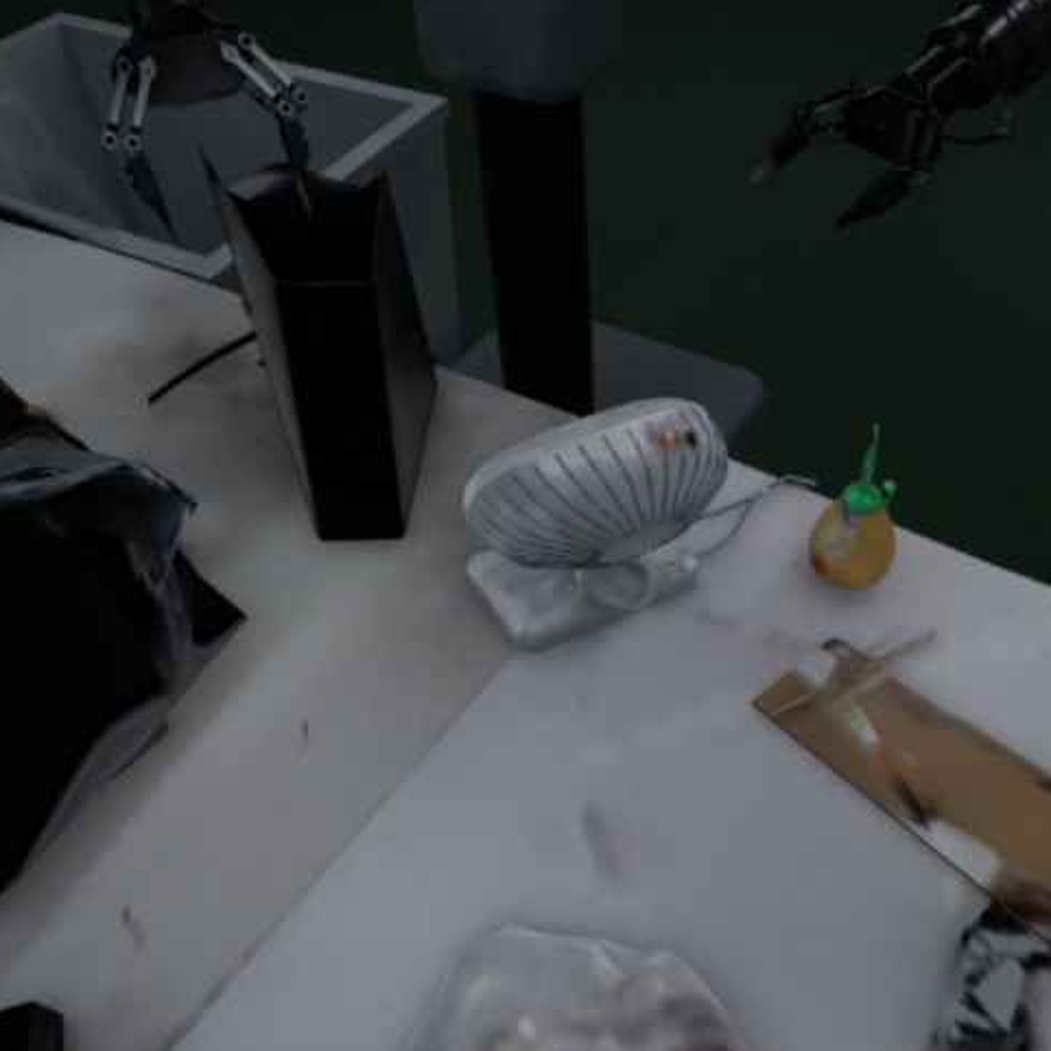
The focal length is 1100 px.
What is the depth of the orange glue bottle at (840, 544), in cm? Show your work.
Real size ≈ 6.2 cm
Endpoints: (808, 538), (895, 555)
Size in pixels = √((895 − 808)² + (555 − 538)²) = 89 px
Depth = focal length × real size ÷ size in pixels = 1100 × 6.2 ÷ 89 = 76.6 cm
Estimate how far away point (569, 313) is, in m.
1.425
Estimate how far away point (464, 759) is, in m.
0.717
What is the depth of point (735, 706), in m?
0.740
